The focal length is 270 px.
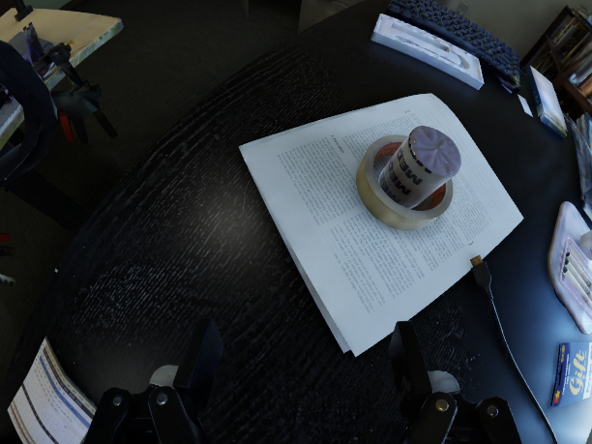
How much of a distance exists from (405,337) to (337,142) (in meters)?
0.223

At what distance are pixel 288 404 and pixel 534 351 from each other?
0.973 feet

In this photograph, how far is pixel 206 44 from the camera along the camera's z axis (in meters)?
1.376

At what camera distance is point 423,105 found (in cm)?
30.9

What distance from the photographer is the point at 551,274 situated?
244 millimetres

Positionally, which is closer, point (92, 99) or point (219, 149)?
point (219, 149)

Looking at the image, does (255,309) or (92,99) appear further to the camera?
(92,99)

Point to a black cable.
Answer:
(478, 273)

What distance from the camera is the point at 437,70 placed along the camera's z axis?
363mm

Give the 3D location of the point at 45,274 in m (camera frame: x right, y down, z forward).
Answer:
(-1.117, 0.218, 0.843)

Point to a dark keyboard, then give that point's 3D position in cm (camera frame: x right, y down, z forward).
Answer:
(407, 9), at (20.3, -41.2, 38.2)

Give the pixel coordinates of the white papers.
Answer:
[362,266]

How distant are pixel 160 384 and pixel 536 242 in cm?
42.0

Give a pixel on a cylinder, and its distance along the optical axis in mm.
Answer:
(420, 178), 200 mm

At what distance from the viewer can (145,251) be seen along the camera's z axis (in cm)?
22.5

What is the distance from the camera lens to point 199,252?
0.230 meters

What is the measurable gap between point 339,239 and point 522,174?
1.047 feet

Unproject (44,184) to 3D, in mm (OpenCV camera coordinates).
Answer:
(-613, -94, 462)

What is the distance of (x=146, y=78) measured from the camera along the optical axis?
1.245 m

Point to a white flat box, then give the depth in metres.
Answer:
(440,52), 0.362 metres

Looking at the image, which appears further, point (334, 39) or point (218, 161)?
point (334, 39)

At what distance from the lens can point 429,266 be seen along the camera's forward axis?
23.6 centimetres
